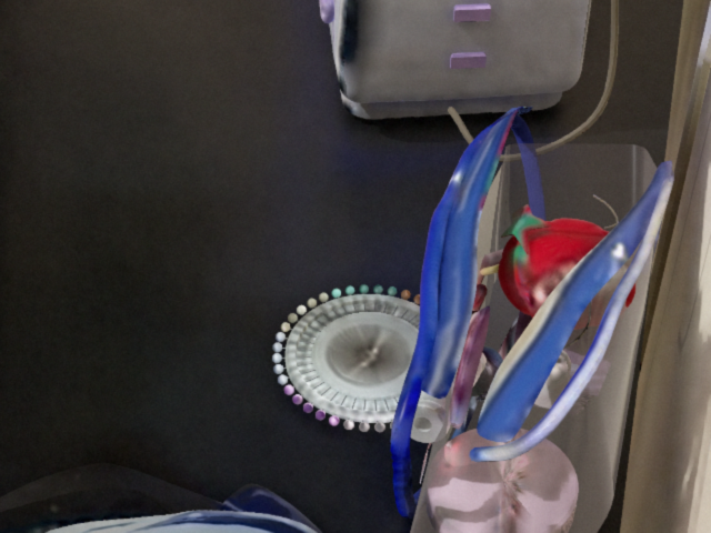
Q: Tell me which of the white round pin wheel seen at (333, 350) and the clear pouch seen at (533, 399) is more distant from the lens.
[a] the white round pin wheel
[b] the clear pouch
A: [a]
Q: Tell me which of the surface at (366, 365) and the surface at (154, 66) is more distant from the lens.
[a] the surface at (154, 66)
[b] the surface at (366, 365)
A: [a]
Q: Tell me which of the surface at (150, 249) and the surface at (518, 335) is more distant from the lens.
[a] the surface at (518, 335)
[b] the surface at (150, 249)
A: [b]
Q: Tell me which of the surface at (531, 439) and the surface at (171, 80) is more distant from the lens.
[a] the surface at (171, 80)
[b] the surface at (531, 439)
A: [a]
